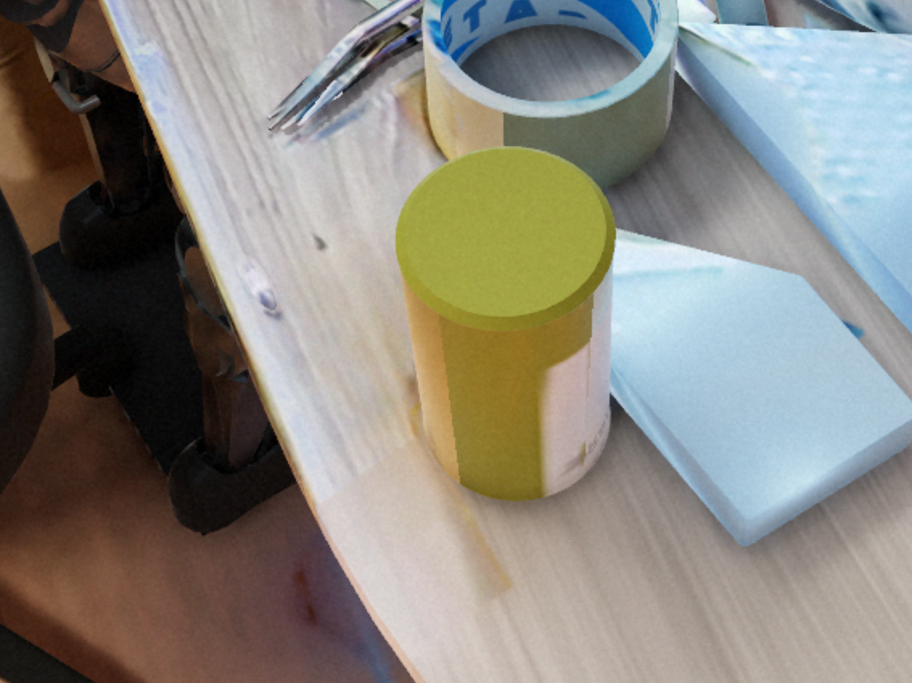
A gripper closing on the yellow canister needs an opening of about 62 mm.
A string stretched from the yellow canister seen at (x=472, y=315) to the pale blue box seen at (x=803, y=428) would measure 143 mm.
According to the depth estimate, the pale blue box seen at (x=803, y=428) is 632 mm from the camera.
